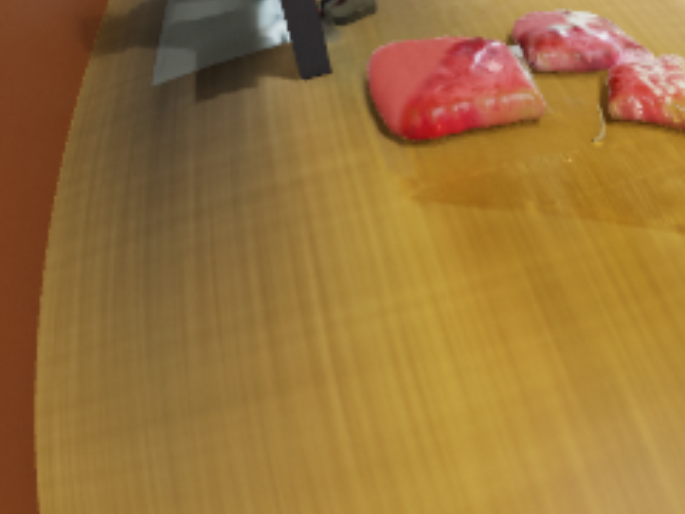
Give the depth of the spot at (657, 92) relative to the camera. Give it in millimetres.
669 millimetres

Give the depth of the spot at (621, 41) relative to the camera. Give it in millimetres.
743 millimetres

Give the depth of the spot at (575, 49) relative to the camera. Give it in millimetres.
747 millimetres

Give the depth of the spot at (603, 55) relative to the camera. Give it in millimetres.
742 millimetres

